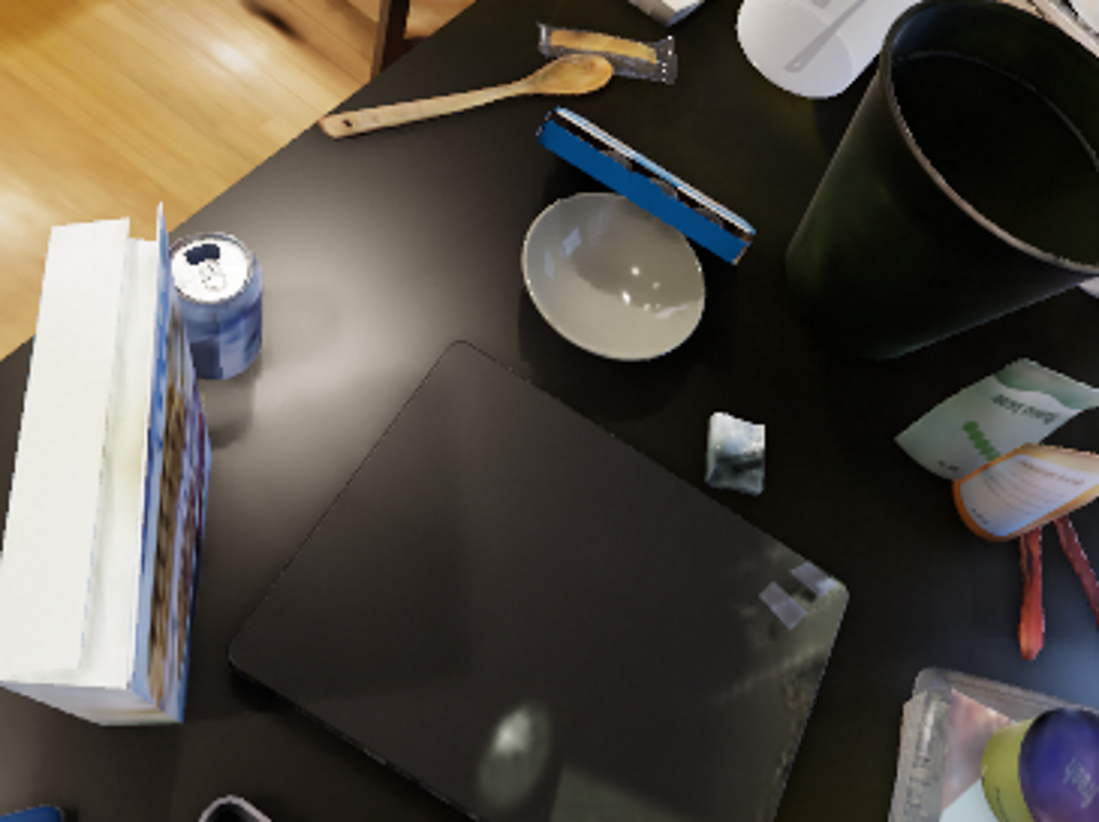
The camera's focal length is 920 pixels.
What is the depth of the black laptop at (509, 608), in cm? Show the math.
Real size ≈ 38.3 cm
Edges: (337, 497), (785, 786)
Size in pixels = sqrt((785 - 337)^2 + (786 - 497)^2) = 533 px
Distance from the camera = focal length * real size / size in pixels = 920 * 38.3 / 533 = 66.1 cm
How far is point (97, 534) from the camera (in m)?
0.361
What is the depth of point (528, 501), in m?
0.700
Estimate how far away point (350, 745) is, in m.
0.605
